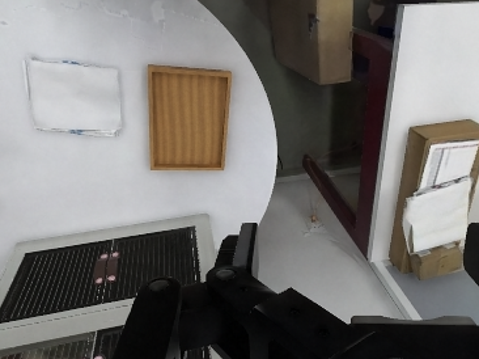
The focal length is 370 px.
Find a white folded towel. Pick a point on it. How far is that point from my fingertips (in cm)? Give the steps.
Where the fingertips would meet: at (353, 232), depth: about 16.8 cm
White folded towel: at (70, 105), depth: about 75.9 cm
Ahead = object depth - fingertip depth = 75.9 - 16.8 = 59.1 cm
Right of the fingertips: about -43.5 cm
Down from the fingertips: about -18.7 cm
Total distance = sqrt(ahead^2 + right^2 + down^2) = sqrt(59.1^2 + (-43.5)^2 + (-18.7)^2) = 75.7 cm
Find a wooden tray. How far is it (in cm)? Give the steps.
Location: (183, 134)
Edge pixels: (187, 163), (189, 74)
Span in the image = sqrt((189 - 187)^2 + (163 - 74)^2) = 89 px
Actual span: about 20.5 cm
Distance from the camera = focal length * actual span / span in the image = 370 * 20.5 / 89 = 85.2 cm
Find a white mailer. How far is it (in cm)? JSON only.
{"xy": [429, 227], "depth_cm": 102.7}
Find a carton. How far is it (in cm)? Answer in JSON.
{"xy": [308, 28], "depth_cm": 112.9}
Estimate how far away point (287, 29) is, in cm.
130.8
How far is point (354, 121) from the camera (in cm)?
178.4
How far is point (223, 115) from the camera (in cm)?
84.0
